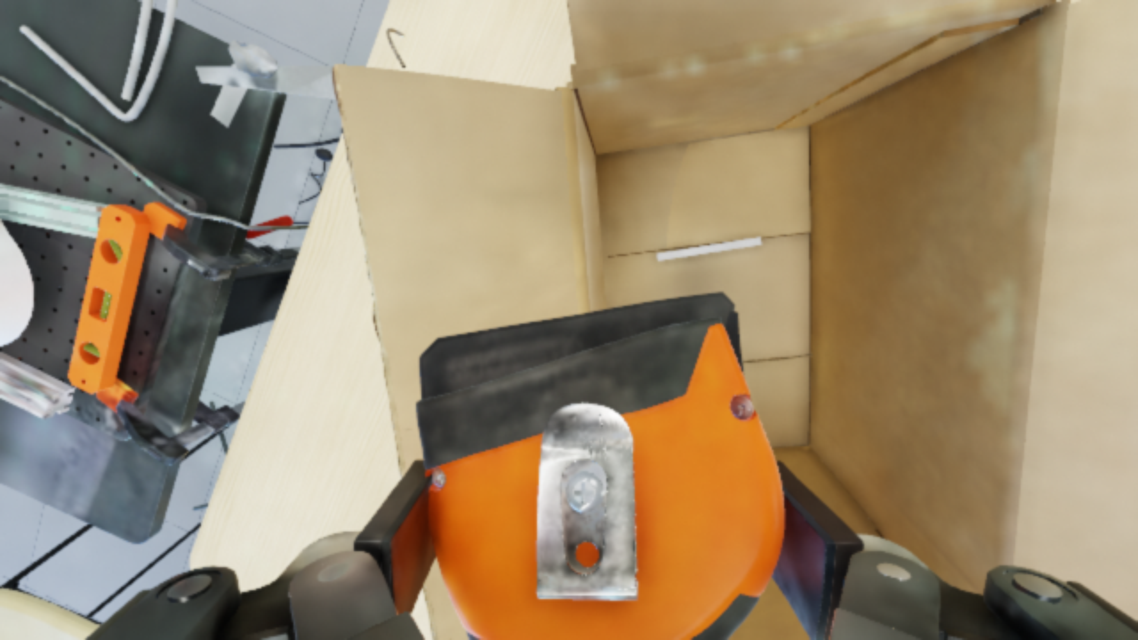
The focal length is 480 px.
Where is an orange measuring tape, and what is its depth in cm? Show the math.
Pixel: (621, 489)
Edges: (428, 510), (775, 457)
Apparent size = √((775 − 428)² + (510 − 457)²) = 351 px
Actual size ≈ 7.5 cm
Depth = focal length × actual size ÷ apparent size = 480 × 7.5 ÷ 351 = 10.3 cm
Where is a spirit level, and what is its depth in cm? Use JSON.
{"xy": [118, 255], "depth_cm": 47.2}
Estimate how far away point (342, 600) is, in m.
0.073
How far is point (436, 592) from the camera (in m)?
0.205
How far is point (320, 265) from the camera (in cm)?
52.2
